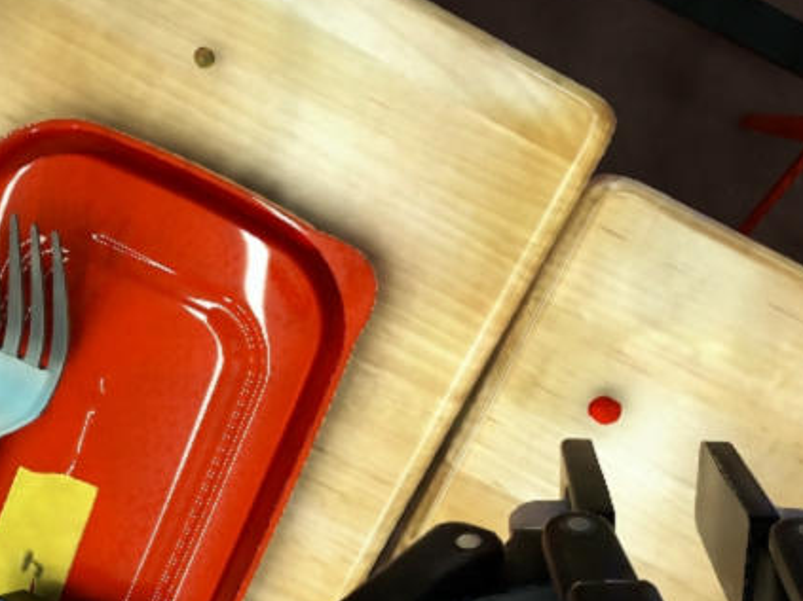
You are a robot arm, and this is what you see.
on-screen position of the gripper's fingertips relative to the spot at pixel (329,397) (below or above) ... Below
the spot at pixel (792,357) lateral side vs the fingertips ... Right
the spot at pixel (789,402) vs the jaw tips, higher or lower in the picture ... Higher
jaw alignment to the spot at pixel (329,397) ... Left 8.2 cm / up 0.6 cm
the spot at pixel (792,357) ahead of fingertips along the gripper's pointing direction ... 4.9 cm
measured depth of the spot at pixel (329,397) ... 20.1 cm
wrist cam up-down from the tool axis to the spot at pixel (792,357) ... Up 1.6 cm
